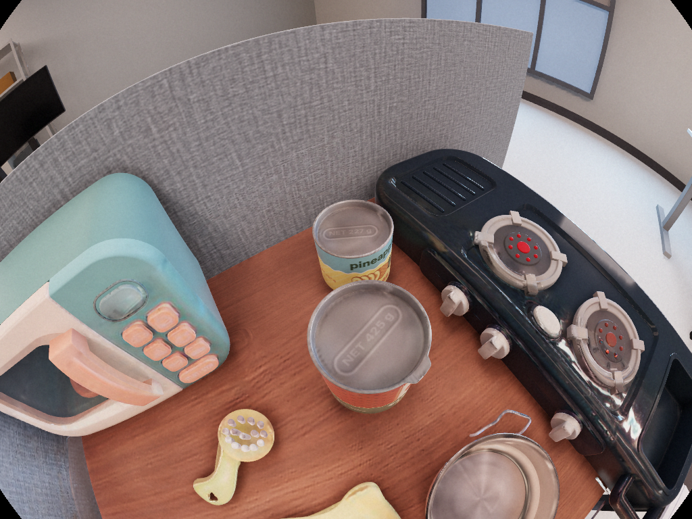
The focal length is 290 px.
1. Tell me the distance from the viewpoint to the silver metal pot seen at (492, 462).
It's roughly 152 millimetres from the lens.
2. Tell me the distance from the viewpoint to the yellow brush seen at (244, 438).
It's roughly 150 millimetres from the lens.
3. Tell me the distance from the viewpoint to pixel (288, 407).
It's roughly 195 millimetres from the lens.
